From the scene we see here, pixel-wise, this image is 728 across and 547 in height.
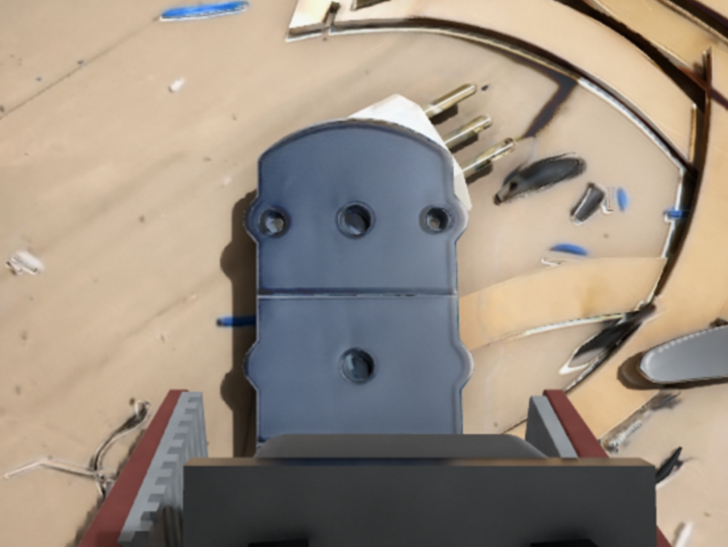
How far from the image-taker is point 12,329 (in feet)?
0.550

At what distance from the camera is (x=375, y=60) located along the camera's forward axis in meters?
0.190

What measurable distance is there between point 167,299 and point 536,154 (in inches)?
4.35

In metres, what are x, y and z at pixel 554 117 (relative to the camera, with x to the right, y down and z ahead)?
(0.055, -0.045, 0.193)

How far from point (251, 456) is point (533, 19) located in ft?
0.479

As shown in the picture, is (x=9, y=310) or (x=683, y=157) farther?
(x=683, y=157)

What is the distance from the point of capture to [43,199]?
0.174m

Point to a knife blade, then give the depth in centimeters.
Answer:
(663,364), 16.9 centimeters

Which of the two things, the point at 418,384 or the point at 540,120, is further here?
the point at 540,120

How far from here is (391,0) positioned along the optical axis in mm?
189

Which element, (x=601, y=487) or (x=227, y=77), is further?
(x=227, y=77)

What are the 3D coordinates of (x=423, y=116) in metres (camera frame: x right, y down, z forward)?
(0.015, -0.040, 0.170)

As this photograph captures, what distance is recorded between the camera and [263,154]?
0.156 metres

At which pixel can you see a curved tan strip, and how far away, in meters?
(691, 266), 0.181 meters

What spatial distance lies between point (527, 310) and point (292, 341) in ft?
0.220

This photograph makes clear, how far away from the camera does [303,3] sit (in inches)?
7.32

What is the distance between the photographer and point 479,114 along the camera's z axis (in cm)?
19.0

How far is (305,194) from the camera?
6.09 inches

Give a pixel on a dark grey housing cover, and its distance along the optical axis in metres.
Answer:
(318,368), 0.150 metres

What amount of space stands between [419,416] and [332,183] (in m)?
0.057
